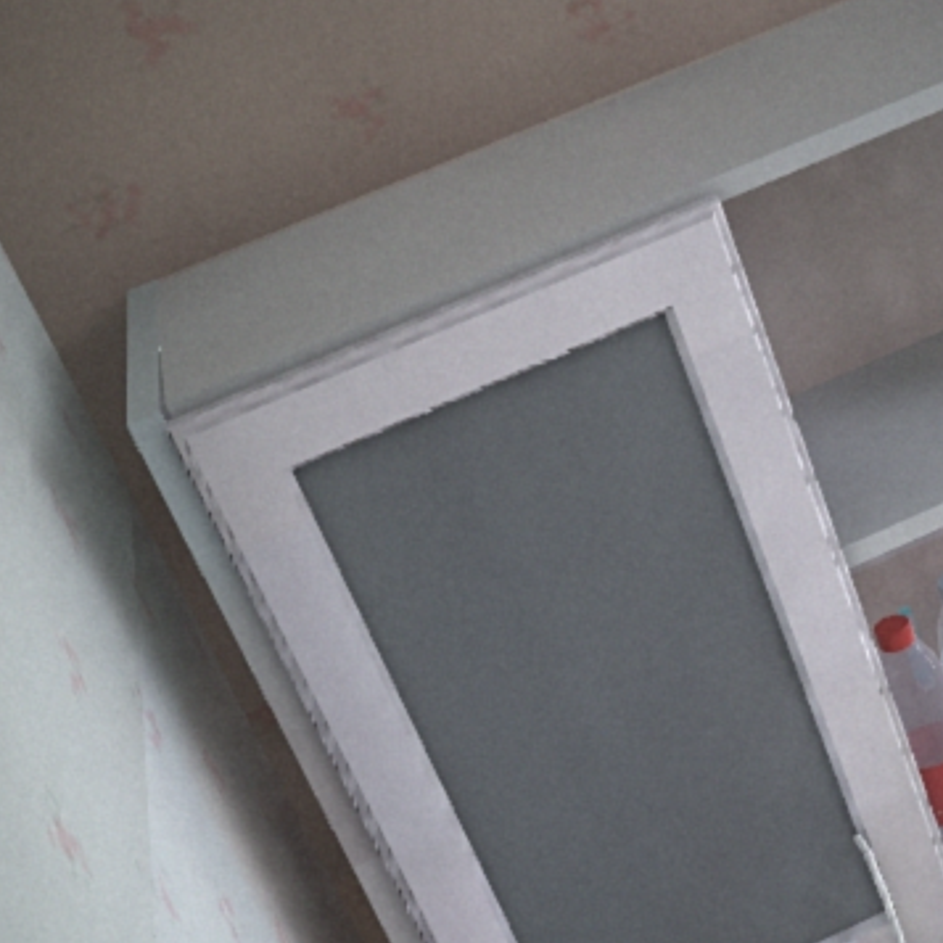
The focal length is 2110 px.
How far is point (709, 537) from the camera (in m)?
1.48
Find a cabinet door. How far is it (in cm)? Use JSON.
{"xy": [616, 569], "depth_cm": 146.5}
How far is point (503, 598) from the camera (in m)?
1.45
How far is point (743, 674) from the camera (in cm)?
152.5
